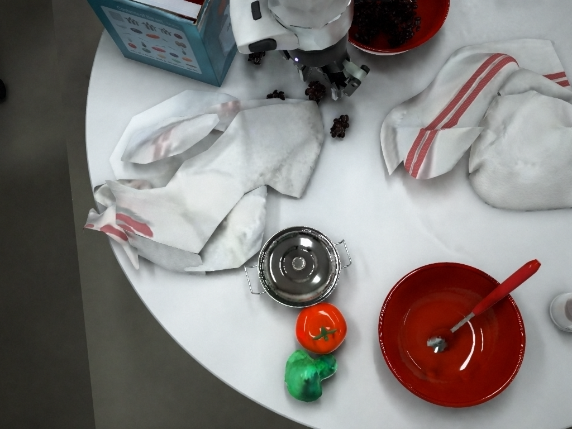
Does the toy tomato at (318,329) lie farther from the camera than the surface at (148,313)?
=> no
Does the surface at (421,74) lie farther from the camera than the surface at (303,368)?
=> yes
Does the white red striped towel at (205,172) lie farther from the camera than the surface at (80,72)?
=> no
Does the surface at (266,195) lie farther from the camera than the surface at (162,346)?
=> no
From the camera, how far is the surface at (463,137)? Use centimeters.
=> 75.0 cm
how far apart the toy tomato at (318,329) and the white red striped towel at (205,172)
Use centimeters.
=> 23.9 cm
